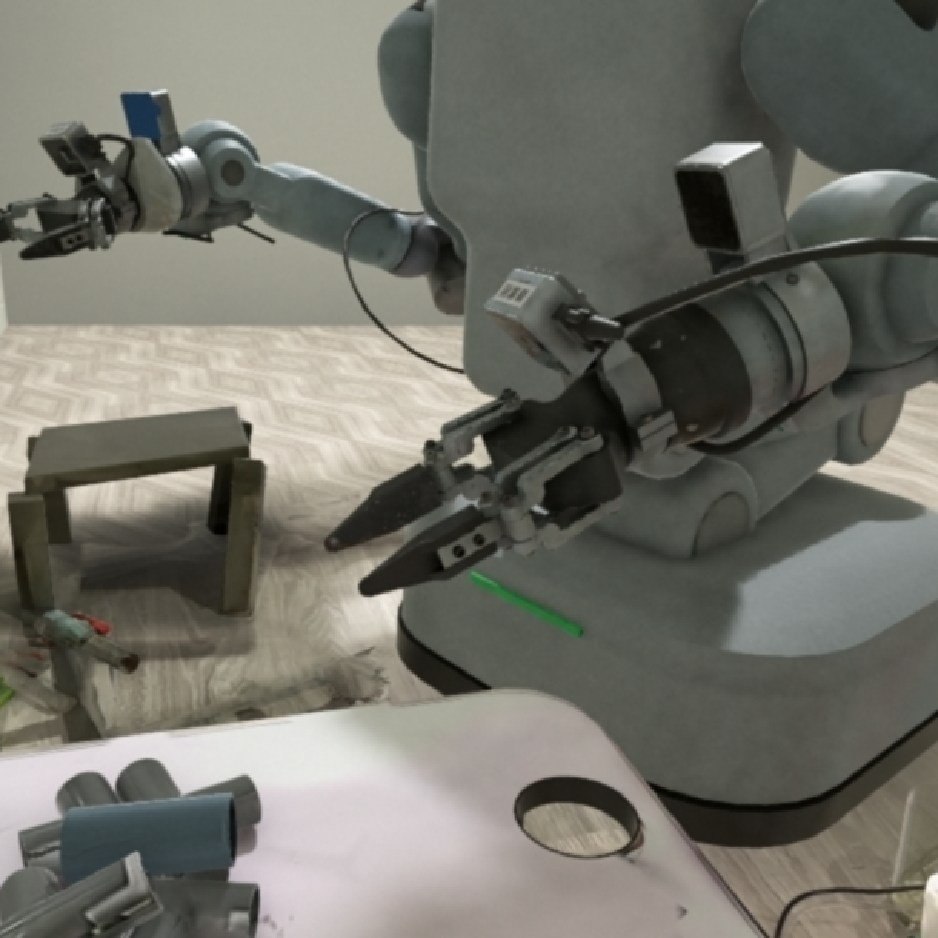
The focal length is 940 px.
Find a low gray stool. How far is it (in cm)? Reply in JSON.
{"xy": [189, 442], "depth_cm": 139.6}
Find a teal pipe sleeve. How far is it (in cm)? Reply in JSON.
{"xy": [174, 832], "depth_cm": 46.9}
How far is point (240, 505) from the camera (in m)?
1.370
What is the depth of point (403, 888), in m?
0.525
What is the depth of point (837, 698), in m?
0.840
